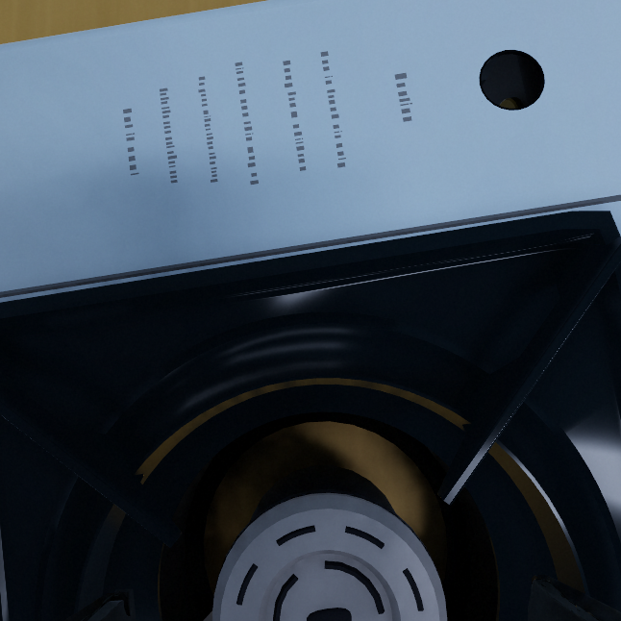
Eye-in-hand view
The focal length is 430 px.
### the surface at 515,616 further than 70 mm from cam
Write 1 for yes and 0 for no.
1

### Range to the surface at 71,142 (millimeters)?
It's roughly 146 mm from the lens.

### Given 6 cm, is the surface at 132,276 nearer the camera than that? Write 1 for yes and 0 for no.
0

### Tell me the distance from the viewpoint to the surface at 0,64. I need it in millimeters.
The depth is 151 mm.

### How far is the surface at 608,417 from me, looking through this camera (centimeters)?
It's about 13.4 cm away.

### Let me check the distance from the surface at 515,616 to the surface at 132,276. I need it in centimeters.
Somewhere around 16.6 cm.

